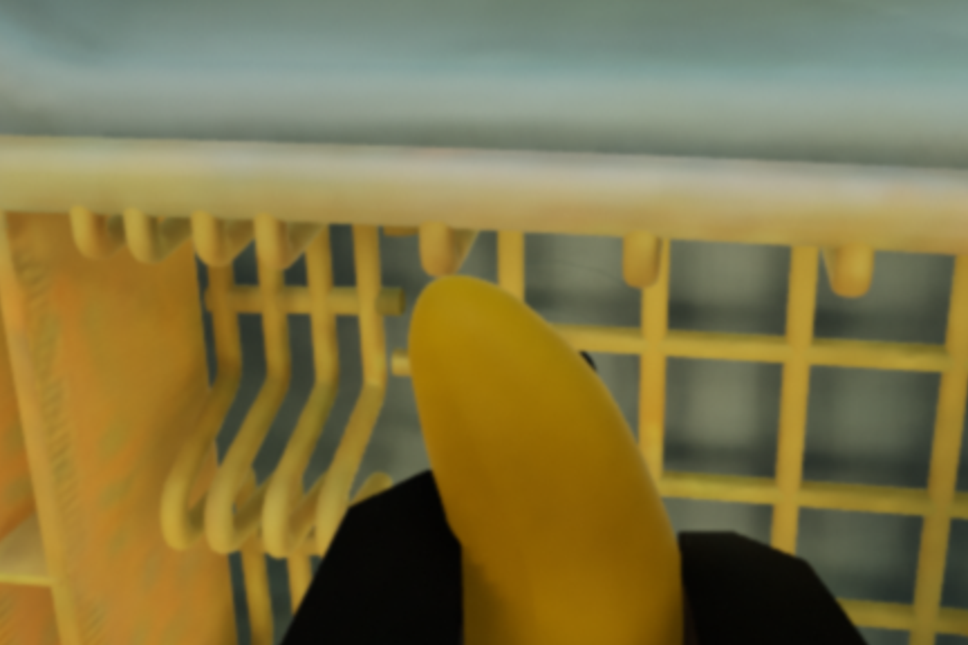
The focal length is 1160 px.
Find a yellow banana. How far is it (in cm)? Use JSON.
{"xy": [563, 513], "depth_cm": 10.1}
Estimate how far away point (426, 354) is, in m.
0.105
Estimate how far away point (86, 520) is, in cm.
16.7
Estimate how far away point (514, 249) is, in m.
0.193
